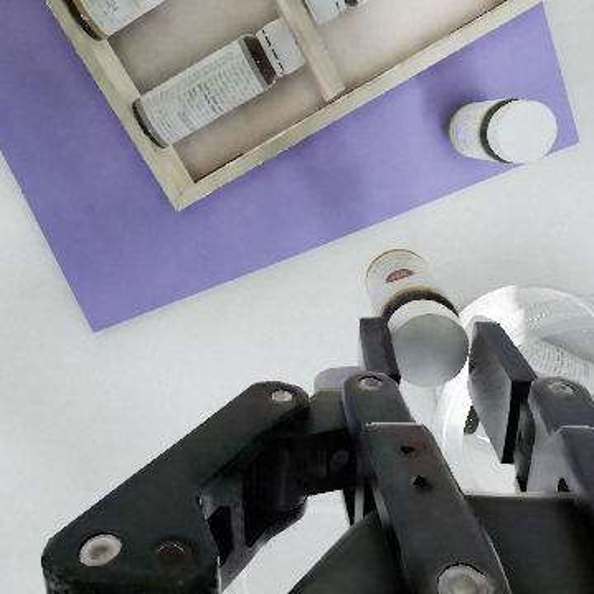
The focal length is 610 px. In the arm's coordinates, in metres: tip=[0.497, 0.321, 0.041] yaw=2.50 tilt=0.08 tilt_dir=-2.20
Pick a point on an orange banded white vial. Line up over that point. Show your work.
Orange banded white vial: at (403, 268)
Where the gripper would land: (395, 290)
Gap right in the picture ≈ -0.001 m
Gap up in the picture ≈ 0.015 m
Picture right, in the arm's axes = (cos(yaw), sin(yaw)) = (cos(2.50), sin(2.50)) = (-0.801, 0.598)
Picture up, in the arm's axes = (-sin(yaw), cos(yaw)) = (-0.598, -0.801)
Move = gap right × picture right + gap up × picture up = -0.001 × (-0.801, 0.598) + 0.015 × (-0.598, -0.801) = (-0.008, -0.013) m
Target = tip + move = (0.497, 0.321) + (-0.008, -0.013) = (0.489, 0.308) m
Length of the move = √((-0.008)² + (-0.013)²) = 0.015 m
Lined up before the move (within 0.02 m)? 0.015 < 0.02, so yes
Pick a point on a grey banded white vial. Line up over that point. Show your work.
Grey banded white vial: at (172, 99)
Where the gripper would land: (395, 290)
Gap right in the picture ≈ -0.094 m
Gap up in the picture ≈ 0.071 m
Picture right, in the arm's axes = (cos(yaw), sin(yaw)) = (cos(2.50), sin(2.50)) = (-0.801, 0.598)
Picture up, in the arm's axes = (-sin(yaw), cos(yaw)) = (-0.598, -0.801)
Move = gap right × picture right + gap up × picture up = -0.094 × (-0.801, 0.598) + 0.071 × (-0.598, -0.801) = (0.033, -0.113) m
Target = tip + move = (0.497, 0.321) + (0.033, -0.113) = (0.530, 0.208) m
Length of the move = √(0.033² + (-0.113)²) = 0.118 m
Lined up before the move (within 0.02 m)? 0.118 ≥ 0.02, so no
